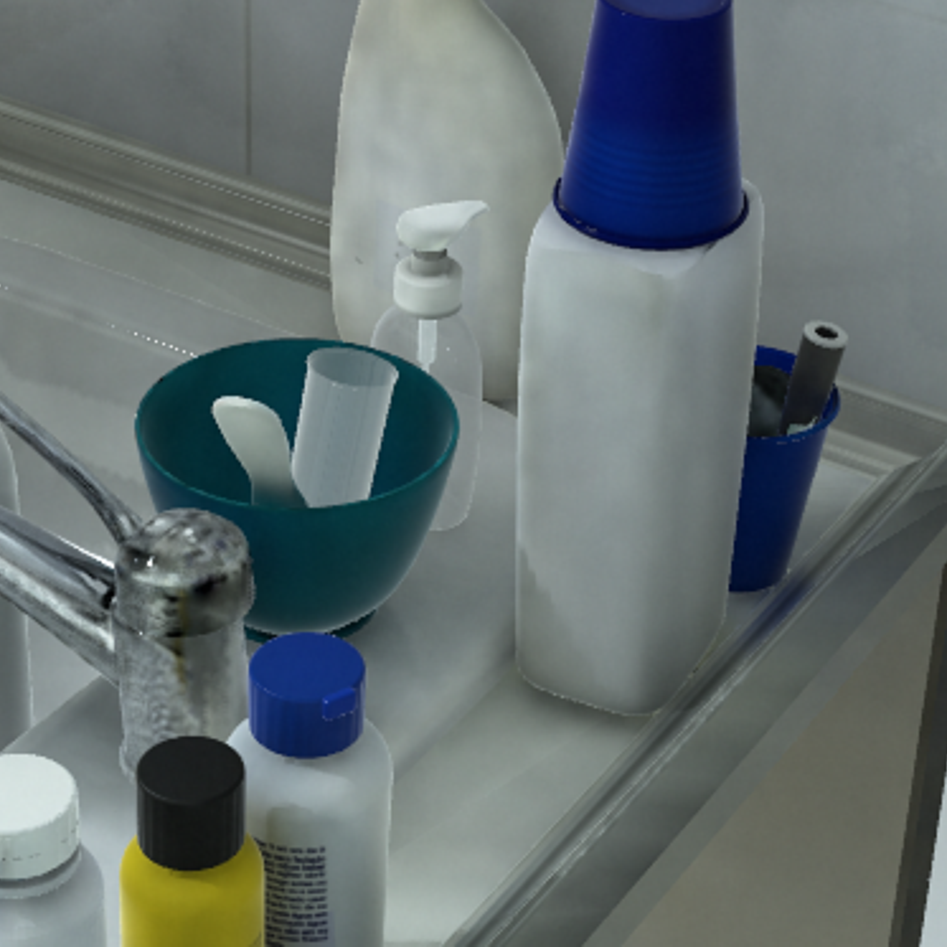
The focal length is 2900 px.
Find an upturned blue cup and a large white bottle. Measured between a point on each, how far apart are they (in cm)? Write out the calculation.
Upturned blue cup: at (656, 92), depth ≈ 99.9 cm
Large white bottle: at (592, 311), depth ≈ 102.9 cm
Offset across the image ≈ 7.8 cm
Depth offset = 102.9 − 99.9 = 3.0 cm
Distance = √(offset across the image² + depth offset²) = √(7.8² + 3.0²) = 8.4 cm
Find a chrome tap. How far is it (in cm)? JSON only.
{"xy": [161, 562], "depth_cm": 99.7}
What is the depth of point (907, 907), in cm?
141.1
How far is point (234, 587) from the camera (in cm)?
100.5
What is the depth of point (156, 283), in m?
1.40
